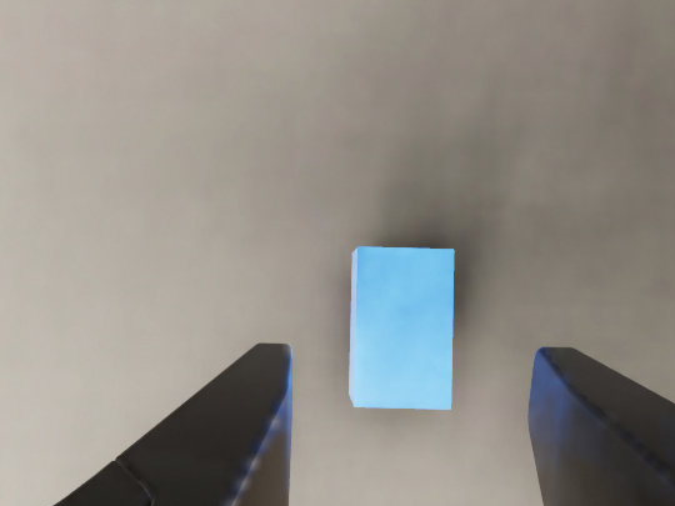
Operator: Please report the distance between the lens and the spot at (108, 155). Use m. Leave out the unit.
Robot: 0.148
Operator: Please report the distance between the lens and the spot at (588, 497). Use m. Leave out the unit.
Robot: 0.089
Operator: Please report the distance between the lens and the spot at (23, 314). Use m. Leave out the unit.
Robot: 0.147
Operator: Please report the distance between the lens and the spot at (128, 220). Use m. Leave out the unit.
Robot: 0.148
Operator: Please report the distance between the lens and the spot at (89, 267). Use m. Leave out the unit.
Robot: 0.148
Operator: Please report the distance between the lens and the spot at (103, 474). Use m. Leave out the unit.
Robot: 0.071
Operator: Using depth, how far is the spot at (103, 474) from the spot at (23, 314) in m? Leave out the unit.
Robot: 0.082
